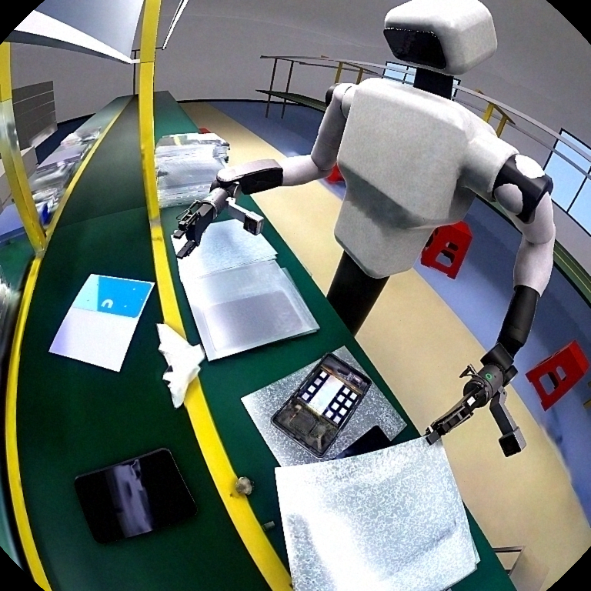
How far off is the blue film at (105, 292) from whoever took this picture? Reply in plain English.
It's roughly 54.3 cm from the lens.
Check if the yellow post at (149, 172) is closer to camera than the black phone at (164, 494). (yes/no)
No.
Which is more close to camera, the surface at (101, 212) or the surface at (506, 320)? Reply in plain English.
The closer one is the surface at (506, 320).
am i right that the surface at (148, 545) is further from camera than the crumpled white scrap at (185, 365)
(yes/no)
No.
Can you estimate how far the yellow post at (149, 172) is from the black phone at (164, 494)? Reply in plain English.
Roughly 77.9 cm in a straight line.
